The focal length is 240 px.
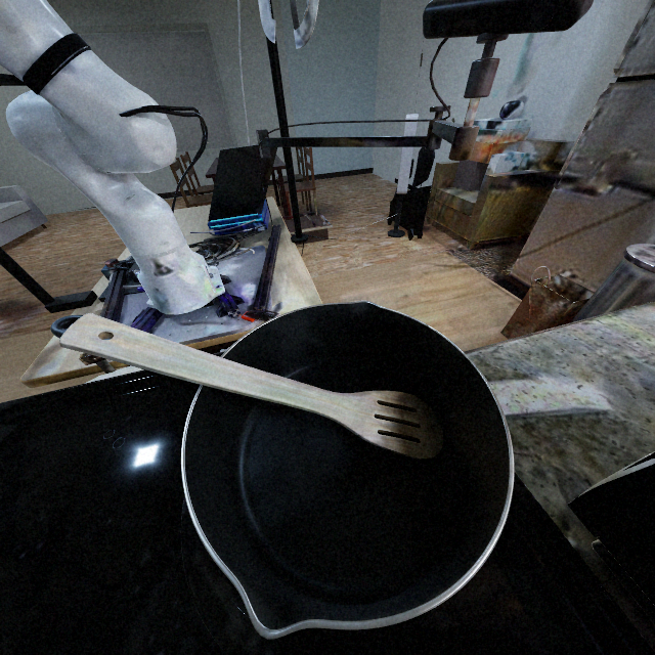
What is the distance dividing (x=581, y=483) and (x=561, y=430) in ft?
0.19

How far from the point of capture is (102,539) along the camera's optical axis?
196 mm

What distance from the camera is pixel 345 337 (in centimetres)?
27.0

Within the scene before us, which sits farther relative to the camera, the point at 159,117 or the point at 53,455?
the point at 159,117

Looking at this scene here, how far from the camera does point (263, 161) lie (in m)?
0.92

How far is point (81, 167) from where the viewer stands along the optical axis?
1.284 ft

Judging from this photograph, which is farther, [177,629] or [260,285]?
[260,285]

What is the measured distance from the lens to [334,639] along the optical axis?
149 mm

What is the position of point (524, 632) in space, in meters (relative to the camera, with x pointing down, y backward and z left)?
(0.193, -0.150, -0.125)

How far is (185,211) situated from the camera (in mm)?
1320

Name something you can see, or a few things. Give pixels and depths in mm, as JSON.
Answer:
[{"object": "wooden spoon", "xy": [159, 355], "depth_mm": 166}]

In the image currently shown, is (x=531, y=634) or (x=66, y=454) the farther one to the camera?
(x=66, y=454)

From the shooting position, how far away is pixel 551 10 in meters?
0.22

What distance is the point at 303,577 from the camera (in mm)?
158

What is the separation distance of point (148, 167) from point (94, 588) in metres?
0.52

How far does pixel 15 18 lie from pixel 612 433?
837mm

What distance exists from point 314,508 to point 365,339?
0.16m

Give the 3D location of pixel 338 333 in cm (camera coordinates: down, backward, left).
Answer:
(0.6, -26.6, -1.2)
